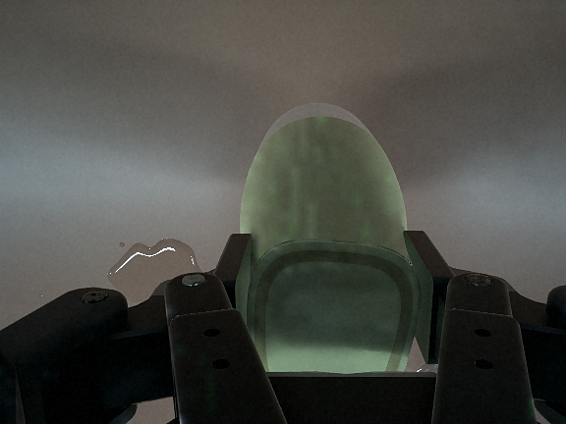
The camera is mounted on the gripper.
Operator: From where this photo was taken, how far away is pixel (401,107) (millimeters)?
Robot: Its depth is about 336 millimeters.
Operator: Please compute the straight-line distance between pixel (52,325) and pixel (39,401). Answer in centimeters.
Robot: Estimated: 1.3 centimeters.
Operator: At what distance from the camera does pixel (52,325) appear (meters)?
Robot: 0.094 meters from the camera.
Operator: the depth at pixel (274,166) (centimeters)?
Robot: Pixel (274,166) sits about 18.8 centimeters away.
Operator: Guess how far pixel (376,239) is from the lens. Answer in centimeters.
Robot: Its depth is about 12.0 centimeters.
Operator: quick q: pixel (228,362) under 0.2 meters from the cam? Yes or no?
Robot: Yes.
